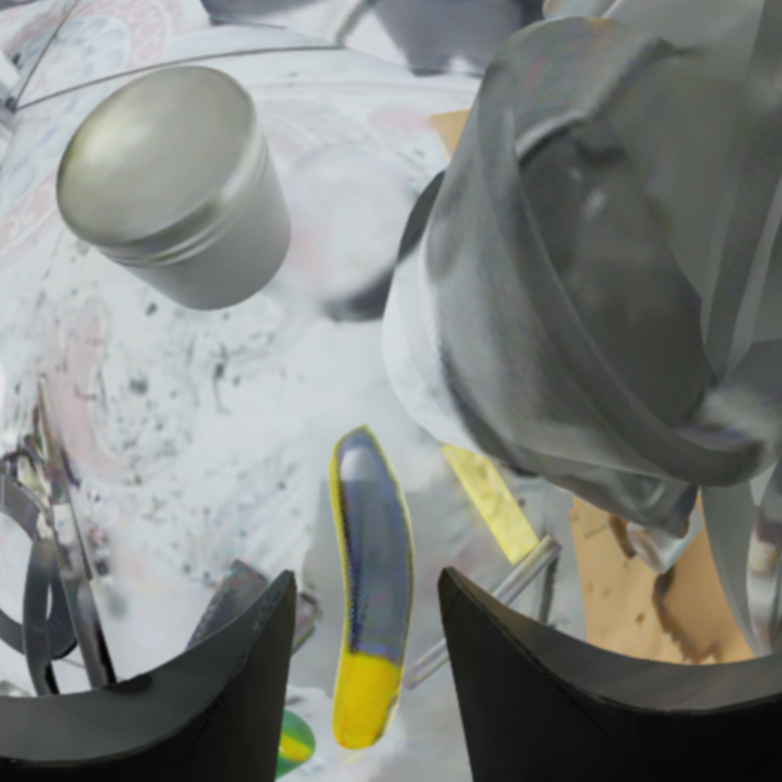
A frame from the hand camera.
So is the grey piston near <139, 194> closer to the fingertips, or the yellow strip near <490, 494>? The yellow strip
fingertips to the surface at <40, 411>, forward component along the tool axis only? 3.8 cm
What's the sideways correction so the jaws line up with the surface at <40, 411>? Left 12.7 cm
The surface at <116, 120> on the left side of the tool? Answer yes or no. Yes
